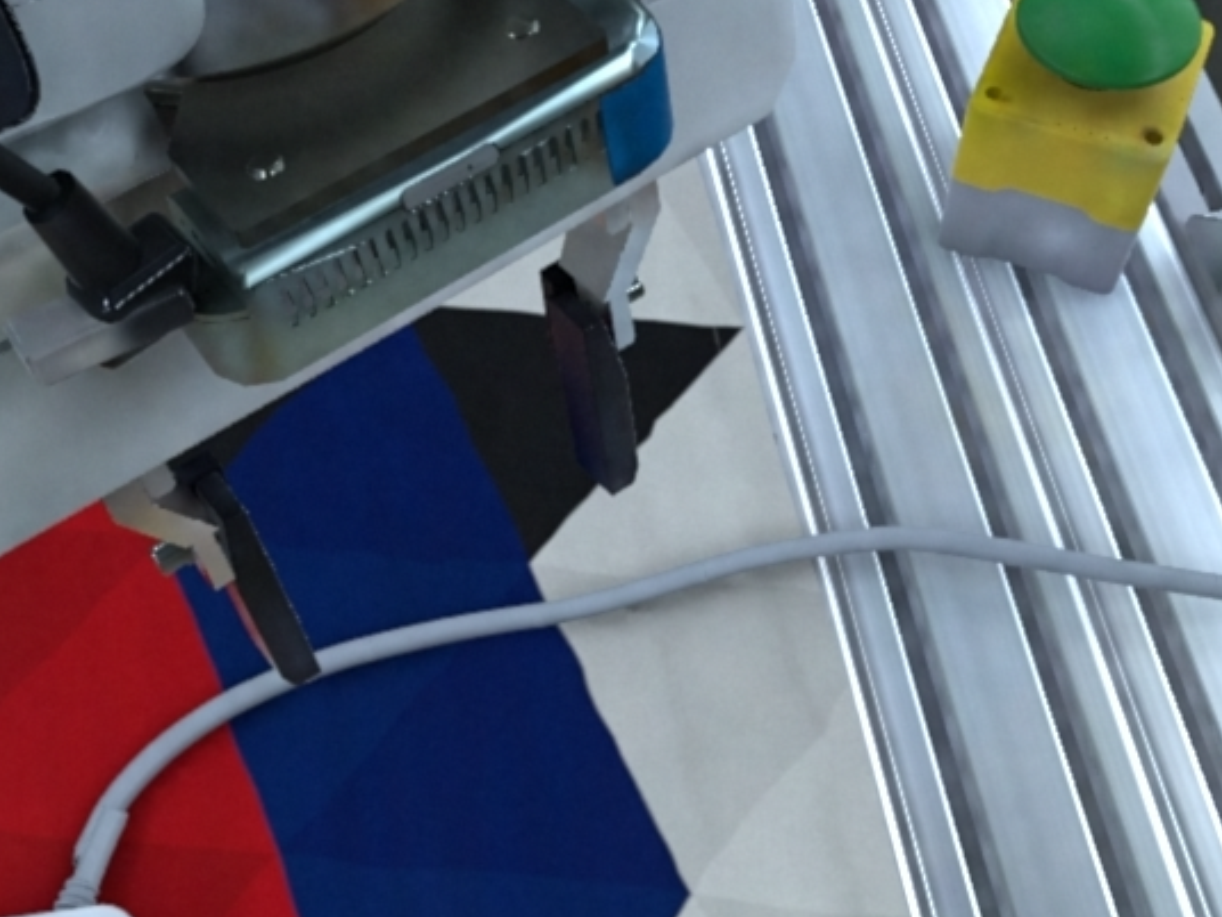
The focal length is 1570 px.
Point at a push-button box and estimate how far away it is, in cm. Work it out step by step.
Location: (1090, 85)
Endpoints: (976, 84), (1173, 150)
Apparent size = sqrt((1173 - 976)^2 + (150 - 84)^2) = 208 px
True size ≈ 6.9 cm
Distance from the camera = focal length * true size / apparent size = 1570 * 6.9 / 208 = 52.1 cm
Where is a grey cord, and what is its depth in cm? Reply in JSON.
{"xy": [812, 544], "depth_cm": 50.5}
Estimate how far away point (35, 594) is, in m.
0.52
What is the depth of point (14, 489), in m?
0.27
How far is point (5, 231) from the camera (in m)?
0.23
